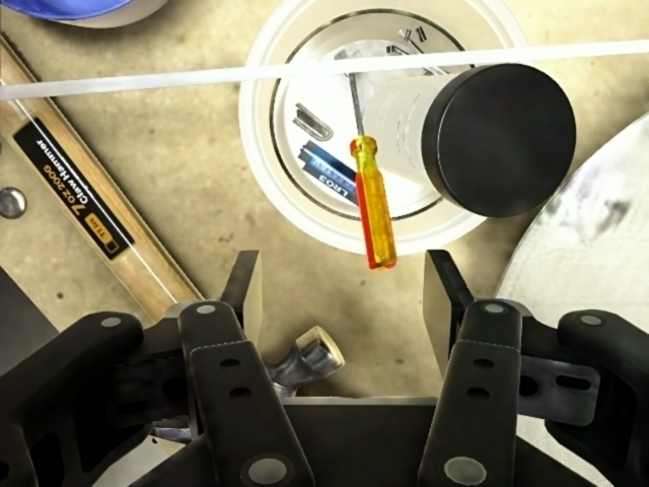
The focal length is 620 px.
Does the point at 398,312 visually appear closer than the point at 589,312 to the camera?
No

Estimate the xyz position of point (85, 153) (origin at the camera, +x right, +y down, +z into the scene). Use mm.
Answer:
(-112, -42, 292)

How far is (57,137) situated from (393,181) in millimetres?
160

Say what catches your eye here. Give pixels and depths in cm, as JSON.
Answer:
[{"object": "shiny metal disc", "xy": [8, 208], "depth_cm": 30.9}, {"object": "white zip tie", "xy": [260, 70], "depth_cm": 23.8}, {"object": "small battery", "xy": [333, 166], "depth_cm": 29.7}]

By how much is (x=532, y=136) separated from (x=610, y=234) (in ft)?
0.27

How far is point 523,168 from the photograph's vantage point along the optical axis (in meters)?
0.20

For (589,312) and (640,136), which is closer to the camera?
(589,312)

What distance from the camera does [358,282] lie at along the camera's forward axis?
12.69 inches

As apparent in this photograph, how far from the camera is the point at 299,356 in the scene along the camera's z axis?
30.6cm

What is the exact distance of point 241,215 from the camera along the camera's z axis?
31.5 cm

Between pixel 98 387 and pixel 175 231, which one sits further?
pixel 175 231

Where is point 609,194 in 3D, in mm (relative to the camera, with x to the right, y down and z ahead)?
(118, -20, 257)

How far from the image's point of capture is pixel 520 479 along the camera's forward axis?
0.287 feet

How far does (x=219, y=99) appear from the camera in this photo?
30.5 centimetres

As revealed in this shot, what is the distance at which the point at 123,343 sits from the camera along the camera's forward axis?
12.1 centimetres

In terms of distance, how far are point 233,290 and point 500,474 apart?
0.269 ft

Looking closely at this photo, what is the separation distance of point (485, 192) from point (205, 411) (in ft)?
0.45

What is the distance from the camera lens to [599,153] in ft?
0.84
